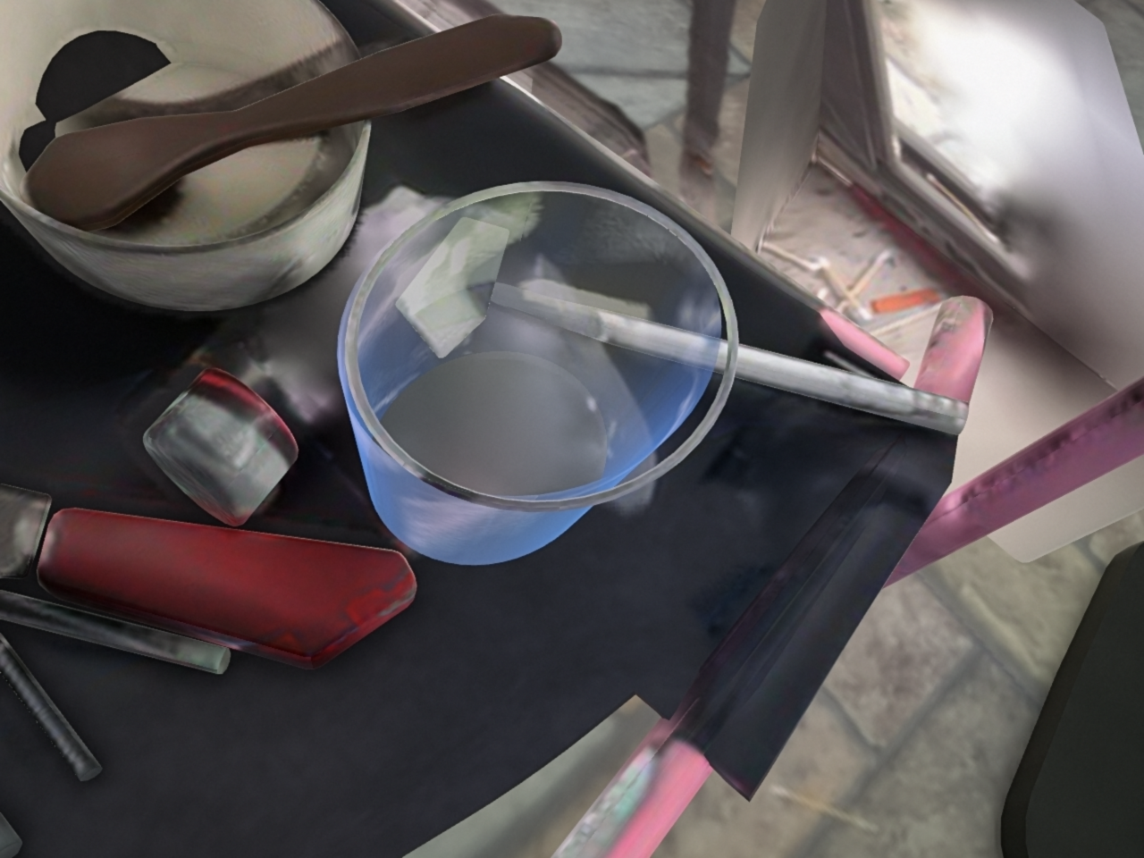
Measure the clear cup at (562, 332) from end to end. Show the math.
True size: about 9.8 cm
Edges: (360, 454), (703, 249)
Apparent size = sqrt((703 - 360)^2 + (454 - 249)^2) = 400 px
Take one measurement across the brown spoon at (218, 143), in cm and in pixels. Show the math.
True size: about 16.5 cm
Edges: (21, 198), (561, 48)
Apparent size = sqrt((561 - 21)^2 + (198 - 48)^2) = 560 px
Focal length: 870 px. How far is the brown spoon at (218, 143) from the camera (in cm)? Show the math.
Distance = focal length * true size / apparent size = 870 * 16.5 / 560 = 25.6 cm
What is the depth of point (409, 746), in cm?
23.3
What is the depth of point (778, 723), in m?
0.228
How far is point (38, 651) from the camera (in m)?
0.226
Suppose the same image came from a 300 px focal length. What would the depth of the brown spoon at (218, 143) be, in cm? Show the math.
Distance = focal length * true size / apparent size = 300 * 16.5 / 560 = 8.8 cm
